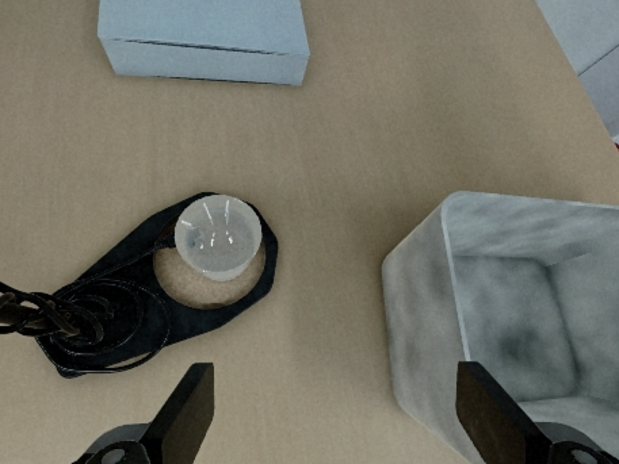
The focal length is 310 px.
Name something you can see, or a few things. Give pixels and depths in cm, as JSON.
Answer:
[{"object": "black flexible cord", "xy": [10, 294], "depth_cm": 17.3}, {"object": "translucent cup", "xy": [222, 218], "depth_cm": 32.9}]

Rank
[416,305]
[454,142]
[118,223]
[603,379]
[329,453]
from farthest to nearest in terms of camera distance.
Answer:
[454,142] > [603,379] > [118,223] > [329,453] > [416,305]

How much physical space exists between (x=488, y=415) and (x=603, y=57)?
1.570 meters

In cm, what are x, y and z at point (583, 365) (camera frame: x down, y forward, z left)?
(17.4, 39.5, -35.8)

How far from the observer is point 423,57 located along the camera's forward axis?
1.763 feet

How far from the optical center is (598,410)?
1.118 feet

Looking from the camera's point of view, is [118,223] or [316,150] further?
[316,150]

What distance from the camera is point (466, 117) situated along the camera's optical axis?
1.687ft

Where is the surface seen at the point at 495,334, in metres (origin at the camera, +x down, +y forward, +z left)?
(0.131, 0.393, -0.240)

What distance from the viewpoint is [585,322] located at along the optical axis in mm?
395

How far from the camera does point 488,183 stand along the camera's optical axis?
478 millimetres

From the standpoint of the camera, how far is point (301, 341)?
0.344 metres

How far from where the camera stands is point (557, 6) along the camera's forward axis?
0.828m

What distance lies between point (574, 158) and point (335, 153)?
1.525 ft

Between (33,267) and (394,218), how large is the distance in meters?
0.405

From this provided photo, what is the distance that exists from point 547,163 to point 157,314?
640mm

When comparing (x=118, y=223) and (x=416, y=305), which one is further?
(x=118, y=223)

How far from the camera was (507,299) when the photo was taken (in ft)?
1.355
